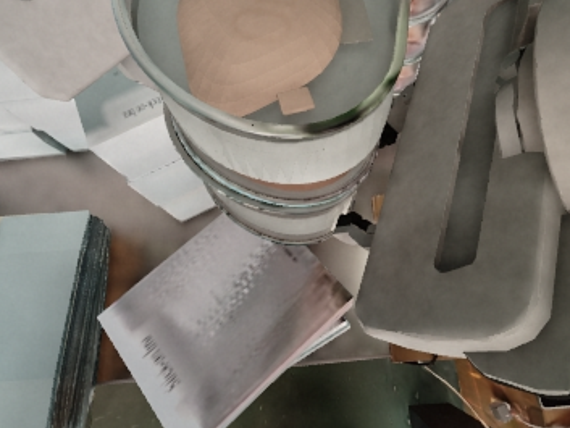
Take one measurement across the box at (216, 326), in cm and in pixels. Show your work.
Real size ≈ 17.0 cm
Opposite edges: (141, 389), (308, 250)
Size in the image = √((308 - 141)² + (389 - 250)²) = 217 px
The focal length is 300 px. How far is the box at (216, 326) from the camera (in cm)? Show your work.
Distance = focal length · real size / size in the image = 300 · 17.0 / 217 = 23.5 cm
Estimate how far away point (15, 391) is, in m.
0.374
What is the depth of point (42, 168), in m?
0.561
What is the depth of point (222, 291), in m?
0.255
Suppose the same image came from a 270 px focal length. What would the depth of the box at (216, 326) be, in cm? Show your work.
Distance = focal length · real size / size in the image = 270 · 17.0 / 217 = 21.2 cm
